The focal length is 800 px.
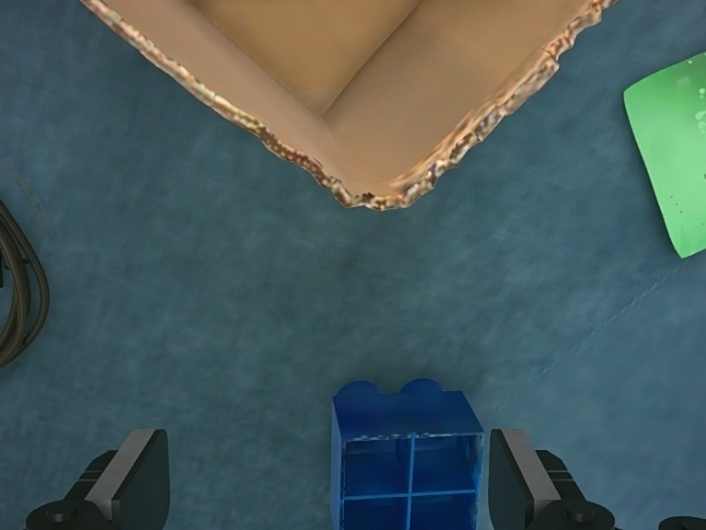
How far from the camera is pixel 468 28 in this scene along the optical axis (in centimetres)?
26.2

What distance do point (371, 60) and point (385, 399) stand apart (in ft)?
0.50

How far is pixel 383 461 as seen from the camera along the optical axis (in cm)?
38.2

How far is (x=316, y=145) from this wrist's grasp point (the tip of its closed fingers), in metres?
0.10

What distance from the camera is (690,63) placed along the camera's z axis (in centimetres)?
36.5

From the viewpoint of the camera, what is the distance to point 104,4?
0.18 metres

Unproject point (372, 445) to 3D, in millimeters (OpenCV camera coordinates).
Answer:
(10, 87, 388)

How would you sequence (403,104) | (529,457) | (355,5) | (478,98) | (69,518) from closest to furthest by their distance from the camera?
1. (69,518)
2. (529,457)
3. (478,98)
4. (403,104)
5. (355,5)

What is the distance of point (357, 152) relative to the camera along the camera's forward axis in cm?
25.4

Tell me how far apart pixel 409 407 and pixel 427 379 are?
0.113ft

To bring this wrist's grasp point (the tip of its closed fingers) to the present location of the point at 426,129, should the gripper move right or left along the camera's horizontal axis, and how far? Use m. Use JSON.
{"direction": "right", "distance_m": 0.026}

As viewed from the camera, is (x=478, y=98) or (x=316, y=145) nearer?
(x=478, y=98)

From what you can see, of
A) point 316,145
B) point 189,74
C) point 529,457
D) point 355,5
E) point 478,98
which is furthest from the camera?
point 355,5

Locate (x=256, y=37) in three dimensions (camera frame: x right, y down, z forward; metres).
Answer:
(-0.040, -0.095, 0.335)

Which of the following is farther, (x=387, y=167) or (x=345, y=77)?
(x=345, y=77)

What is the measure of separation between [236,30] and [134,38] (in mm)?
156

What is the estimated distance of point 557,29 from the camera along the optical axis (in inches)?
8.18

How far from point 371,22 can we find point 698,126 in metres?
0.16

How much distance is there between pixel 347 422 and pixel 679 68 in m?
0.22

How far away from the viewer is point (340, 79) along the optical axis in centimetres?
34.3

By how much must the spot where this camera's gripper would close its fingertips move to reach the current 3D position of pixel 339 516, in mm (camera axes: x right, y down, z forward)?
(0, 65, 168)

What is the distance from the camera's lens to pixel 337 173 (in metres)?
0.21

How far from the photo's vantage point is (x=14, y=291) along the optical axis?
1.160 feet

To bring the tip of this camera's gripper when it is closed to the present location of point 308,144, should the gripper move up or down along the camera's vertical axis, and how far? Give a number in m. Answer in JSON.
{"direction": "up", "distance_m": 0.080}

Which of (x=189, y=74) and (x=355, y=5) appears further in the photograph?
(x=355, y=5)

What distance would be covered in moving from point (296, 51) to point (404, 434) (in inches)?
6.68

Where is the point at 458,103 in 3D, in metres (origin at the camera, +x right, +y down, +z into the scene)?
(0.029, -0.045, 0.224)
